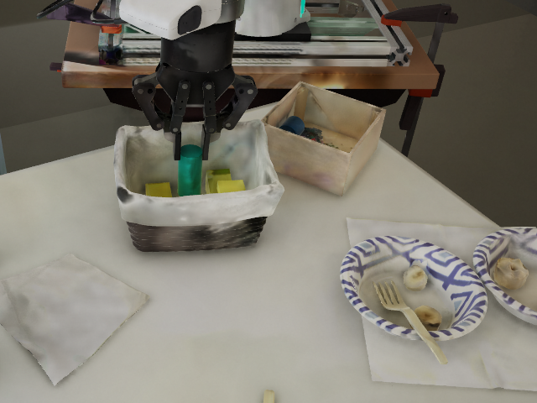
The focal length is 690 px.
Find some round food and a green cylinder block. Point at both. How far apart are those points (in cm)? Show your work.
Round food: pixel (513, 272), depth ≈ 76.2 cm
Green cylinder block: pixel (189, 168), depth ≈ 79.6 cm
Gap across the image ≈ 37.7 cm
Depth gap = 79.6 - 76.2 = 3.4 cm
Straight-line distance = sqrt(gap across the image^2 + depth gap^2) = sqrt(37.7^2 + 3.4^2) = 37.9 cm
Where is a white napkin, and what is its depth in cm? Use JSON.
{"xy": [62, 309], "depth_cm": 70.5}
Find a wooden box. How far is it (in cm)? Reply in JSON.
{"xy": [338, 168], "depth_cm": 86.6}
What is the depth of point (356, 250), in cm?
74.8
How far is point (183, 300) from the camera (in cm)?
72.8
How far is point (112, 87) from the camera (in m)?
1.09
